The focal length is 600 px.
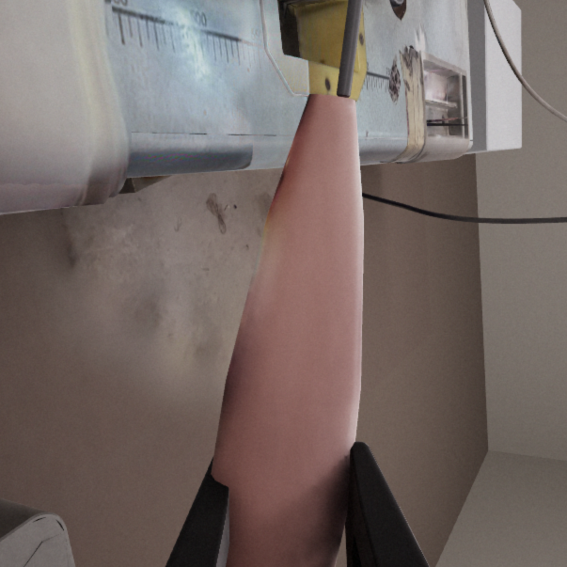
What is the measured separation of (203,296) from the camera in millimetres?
1508

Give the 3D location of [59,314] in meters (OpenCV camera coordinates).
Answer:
(-0.421, 0.058, 1.124)

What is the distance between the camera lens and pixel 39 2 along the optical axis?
0.181 meters

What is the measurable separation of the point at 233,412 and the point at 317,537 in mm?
27

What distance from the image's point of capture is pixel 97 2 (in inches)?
7.91

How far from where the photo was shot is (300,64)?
34.4 centimetres

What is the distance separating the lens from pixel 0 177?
0.176m

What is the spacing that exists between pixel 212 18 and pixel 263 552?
0.243 m

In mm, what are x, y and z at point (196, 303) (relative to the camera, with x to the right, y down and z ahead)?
(-217, 49, 1481)

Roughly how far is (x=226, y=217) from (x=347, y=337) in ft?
4.973

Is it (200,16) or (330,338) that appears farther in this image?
(200,16)

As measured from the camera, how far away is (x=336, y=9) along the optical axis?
0.418 m

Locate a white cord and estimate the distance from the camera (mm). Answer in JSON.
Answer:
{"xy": [505, 50], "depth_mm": 726}

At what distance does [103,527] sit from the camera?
1.218m

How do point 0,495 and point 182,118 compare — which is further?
point 0,495

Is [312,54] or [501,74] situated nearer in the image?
[312,54]

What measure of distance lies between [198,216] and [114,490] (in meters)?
0.662

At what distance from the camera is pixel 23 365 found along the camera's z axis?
1055mm
